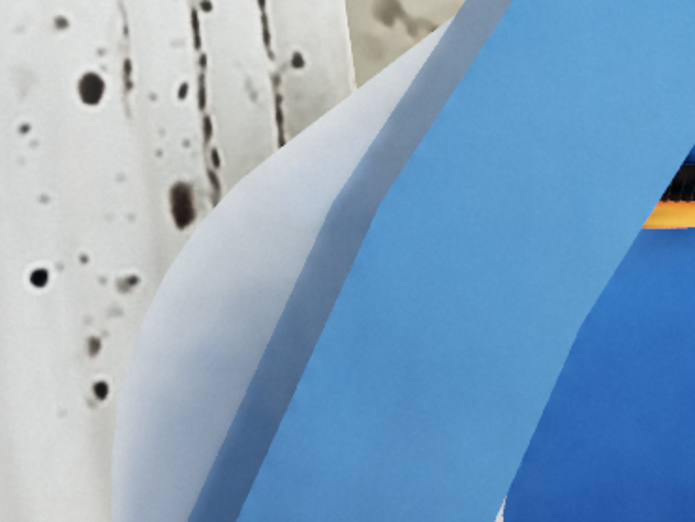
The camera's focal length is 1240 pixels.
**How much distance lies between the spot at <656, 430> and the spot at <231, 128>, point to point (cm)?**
15.8 centimeters

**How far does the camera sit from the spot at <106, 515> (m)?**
0.357 meters

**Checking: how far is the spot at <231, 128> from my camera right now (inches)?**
15.5 inches

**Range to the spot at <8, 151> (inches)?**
13.4 inches

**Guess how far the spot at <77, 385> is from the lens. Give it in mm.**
352 millimeters

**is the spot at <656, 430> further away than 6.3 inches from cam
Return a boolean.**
true

